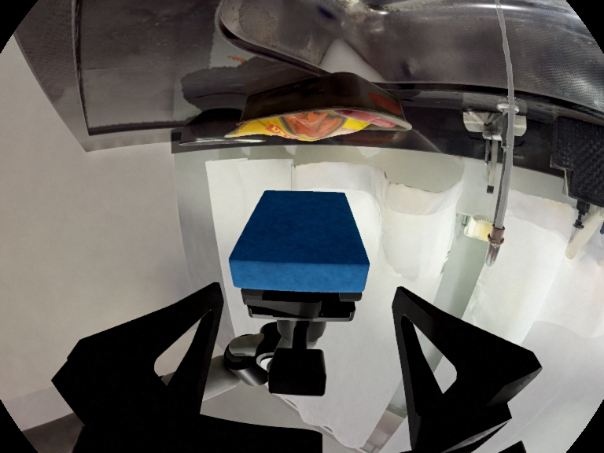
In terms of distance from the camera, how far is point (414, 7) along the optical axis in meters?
0.260

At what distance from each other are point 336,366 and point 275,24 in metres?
0.958

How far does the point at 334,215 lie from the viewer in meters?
0.165

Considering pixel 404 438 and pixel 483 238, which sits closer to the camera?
pixel 483 238

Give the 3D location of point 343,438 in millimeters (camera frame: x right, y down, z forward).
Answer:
(195, 999, 806)

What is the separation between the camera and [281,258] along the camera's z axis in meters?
0.118

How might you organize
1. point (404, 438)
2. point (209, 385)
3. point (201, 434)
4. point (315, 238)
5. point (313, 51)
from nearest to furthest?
point (201, 434) → point (315, 238) → point (209, 385) → point (313, 51) → point (404, 438)

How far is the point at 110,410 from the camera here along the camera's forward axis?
0.097 ft

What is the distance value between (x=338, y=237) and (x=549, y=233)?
0.414 metres

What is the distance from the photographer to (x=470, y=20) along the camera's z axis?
0.718ft

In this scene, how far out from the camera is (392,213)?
1.449 ft

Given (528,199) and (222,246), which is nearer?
(528,199)

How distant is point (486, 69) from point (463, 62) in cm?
4.1

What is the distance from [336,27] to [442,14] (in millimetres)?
194

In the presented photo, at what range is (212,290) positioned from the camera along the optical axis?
0.104 metres

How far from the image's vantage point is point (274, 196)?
0.197 metres

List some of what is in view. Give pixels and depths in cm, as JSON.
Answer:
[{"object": "blue sponge", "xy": [318, 253], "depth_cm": 12.3}]

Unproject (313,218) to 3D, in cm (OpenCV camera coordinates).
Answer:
(0.8, -0.6, 16.0)
